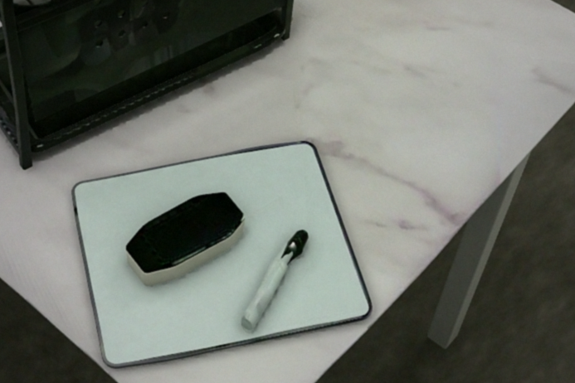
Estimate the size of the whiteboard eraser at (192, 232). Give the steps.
Physical size: about 11.9 cm
Edges: (130, 267), (238, 208)
Size in pixels = sqrt((238 - 130)^2 + (267 - 208)^2) = 123 px
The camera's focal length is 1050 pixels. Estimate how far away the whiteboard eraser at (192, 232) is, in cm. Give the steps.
Depth = focal length * physical size / size in pixels = 1050 * 11.9 / 123 = 101.6 cm
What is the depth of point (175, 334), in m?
0.965
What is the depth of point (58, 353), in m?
1.733
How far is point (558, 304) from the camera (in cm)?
186.4
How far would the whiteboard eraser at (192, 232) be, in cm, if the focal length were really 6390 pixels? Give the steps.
Depth = focal length * physical size / size in pixels = 6390 * 11.9 / 123 = 618.2 cm
